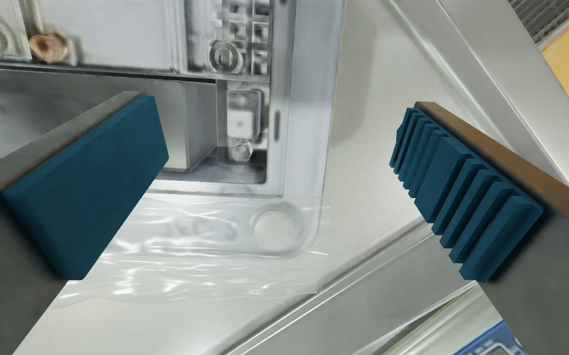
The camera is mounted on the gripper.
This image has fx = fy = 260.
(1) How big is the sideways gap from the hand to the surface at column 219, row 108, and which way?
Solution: 3.5 cm left.
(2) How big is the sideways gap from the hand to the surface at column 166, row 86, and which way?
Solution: 5.4 cm left.
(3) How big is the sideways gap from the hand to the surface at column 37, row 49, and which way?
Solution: 10.6 cm left.
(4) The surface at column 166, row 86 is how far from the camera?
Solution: 12.1 cm.
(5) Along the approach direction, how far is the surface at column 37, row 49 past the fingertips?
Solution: 4.9 cm.
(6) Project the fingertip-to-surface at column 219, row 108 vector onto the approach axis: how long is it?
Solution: 6.5 cm.
